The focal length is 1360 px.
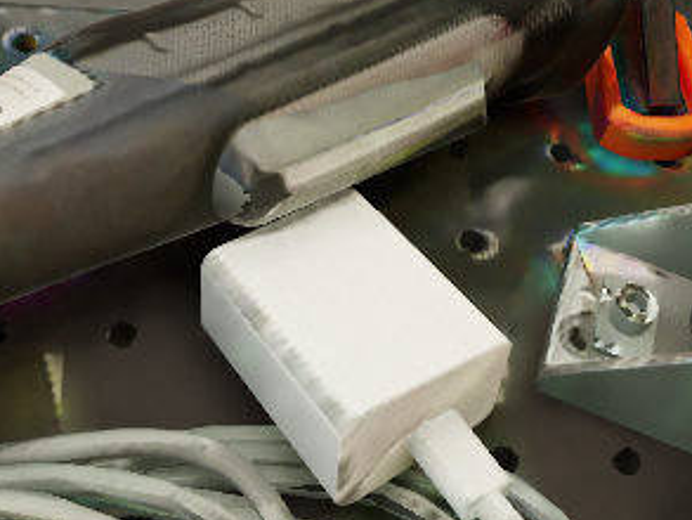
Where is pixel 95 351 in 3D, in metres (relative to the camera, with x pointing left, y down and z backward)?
(0.049, 0.018, -0.267)

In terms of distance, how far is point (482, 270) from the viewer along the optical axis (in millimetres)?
293

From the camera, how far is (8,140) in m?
0.228

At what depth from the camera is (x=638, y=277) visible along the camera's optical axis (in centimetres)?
28.8

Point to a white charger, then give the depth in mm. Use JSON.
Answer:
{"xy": [341, 301], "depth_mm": 247}

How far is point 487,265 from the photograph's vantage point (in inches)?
11.57

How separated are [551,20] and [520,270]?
0.054m

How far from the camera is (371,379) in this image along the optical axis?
0.236m

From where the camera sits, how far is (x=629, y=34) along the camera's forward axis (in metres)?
0.323

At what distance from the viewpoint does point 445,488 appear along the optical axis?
0.776ft

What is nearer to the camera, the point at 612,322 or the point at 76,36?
the point at 76,36

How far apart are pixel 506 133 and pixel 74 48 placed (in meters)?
0.112

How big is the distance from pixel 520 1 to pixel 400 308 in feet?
0.246

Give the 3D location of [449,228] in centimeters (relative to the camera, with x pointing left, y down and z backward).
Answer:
(-2.3, -0.7, -29.8)

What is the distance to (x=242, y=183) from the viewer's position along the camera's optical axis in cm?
24.3

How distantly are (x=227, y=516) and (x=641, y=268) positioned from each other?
108 millimetres

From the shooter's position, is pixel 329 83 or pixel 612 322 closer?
pixel 329 83
